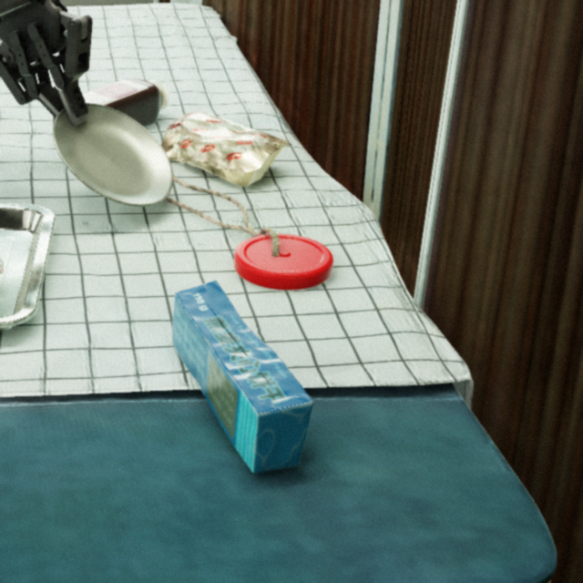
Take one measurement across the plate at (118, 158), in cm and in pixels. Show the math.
Physical size ~ 13.5 cm
Edge pixels: (58, 113), (167, 195)
Size in pixels = sqrt((167 - 58)**2 + (195 - 113)**2) = 136 px
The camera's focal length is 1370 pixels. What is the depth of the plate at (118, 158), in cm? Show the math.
Depth = focal length * physical size / size in pixels = 1370 * 13.5 / 136 = 136.0 cm
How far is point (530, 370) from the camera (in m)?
1.187
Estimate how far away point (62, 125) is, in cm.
136.4
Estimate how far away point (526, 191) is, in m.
1.159
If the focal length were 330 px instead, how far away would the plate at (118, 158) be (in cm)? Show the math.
Depth = focal length * physical size / size in pixels = 330 * 13.5 / 136 = 32.8 cm
